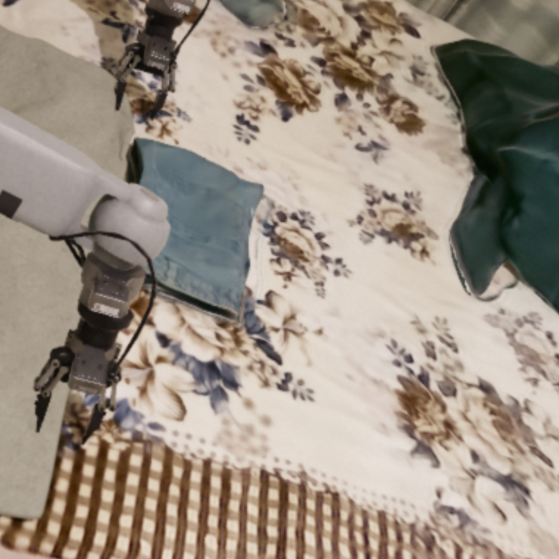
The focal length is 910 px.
[request] camera to pixel x=424, y=497 distance pls
In m, please. A rough figure will do. Number only.
[reply] 1.5
[request] Does pixel x=162, y=168 sit beyond the 2 m mark from the camera? (yes/no)
[reply] no
[request] How far into the scene is pixel x=309, y=305, counting from the camera? In m, please. A rough figure will do. Number only.
[reply] 1.6
[request] Of pixel x=355, y=518 and pixel x=321, y=317, which has the smaller depth?
[reply] pixel x=355, y=518
[request] How far away from the viewer does pixel x=394, y=183 sit? In m, please. A rough figure will do. Number only.
[reply] 2.0
